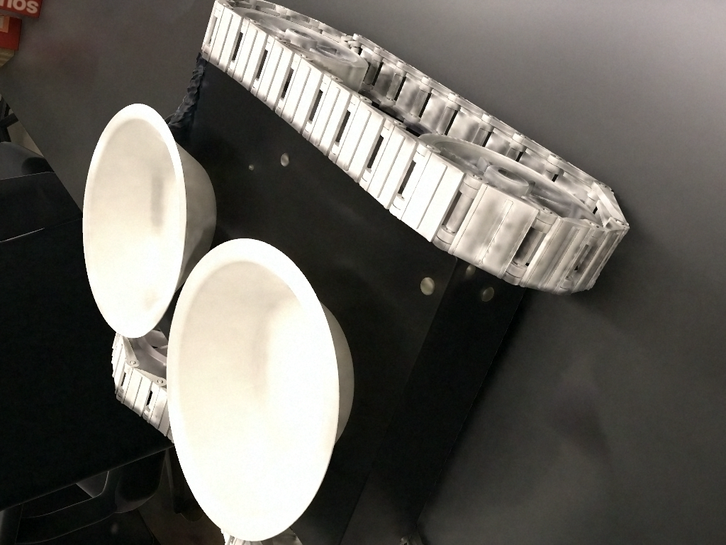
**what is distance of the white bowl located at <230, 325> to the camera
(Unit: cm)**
30.9 centimetres

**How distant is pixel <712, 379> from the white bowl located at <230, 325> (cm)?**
20.0 centimetres

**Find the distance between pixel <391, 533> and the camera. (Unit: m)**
0.318 metres

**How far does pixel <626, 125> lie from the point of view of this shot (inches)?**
10.4 inches

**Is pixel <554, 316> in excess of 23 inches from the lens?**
No

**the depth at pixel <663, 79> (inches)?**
9.9 inches

